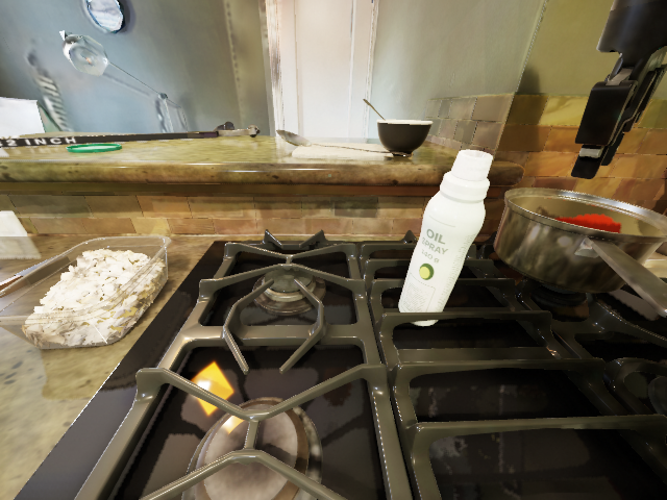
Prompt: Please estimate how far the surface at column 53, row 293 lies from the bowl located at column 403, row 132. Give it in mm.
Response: 600 mm

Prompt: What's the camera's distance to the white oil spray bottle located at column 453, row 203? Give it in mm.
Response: 218 mm

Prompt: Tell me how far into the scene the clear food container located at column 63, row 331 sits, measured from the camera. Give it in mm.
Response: 277 mm

